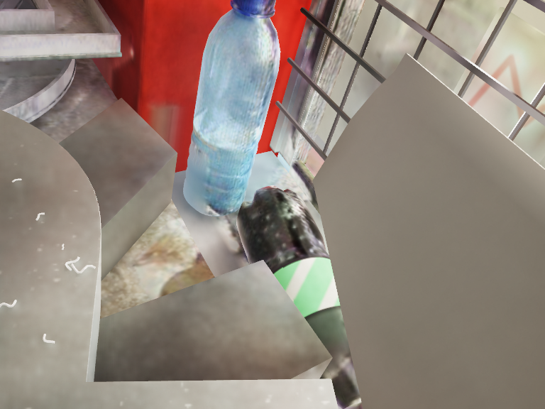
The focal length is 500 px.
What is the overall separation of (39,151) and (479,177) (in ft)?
0.70

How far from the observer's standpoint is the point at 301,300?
14.03 inches

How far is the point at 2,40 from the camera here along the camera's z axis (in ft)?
1.16

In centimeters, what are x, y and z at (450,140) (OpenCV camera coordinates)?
(8.3, -3.0, 23.3)

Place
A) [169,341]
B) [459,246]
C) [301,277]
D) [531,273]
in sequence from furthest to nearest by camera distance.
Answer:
[301,277] → [169,341] → [459,246] → [531,273]

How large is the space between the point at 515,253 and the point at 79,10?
402 mm

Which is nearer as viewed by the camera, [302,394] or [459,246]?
[302,394]

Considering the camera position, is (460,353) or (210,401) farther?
(460,353)

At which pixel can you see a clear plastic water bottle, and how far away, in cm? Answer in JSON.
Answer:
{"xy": [237, 63], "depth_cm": 36.3}

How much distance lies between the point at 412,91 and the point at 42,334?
0.646 ft

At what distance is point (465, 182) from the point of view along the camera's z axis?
228mm

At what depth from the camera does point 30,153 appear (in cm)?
25.1

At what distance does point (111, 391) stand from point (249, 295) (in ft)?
0.38

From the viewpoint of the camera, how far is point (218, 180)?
439 millimetres

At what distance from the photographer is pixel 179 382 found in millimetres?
185

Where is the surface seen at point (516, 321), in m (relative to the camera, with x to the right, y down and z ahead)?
(0.103, 0.049, 0.211)

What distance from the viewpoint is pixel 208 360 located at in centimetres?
24.8

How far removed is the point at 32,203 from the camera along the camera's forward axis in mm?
228
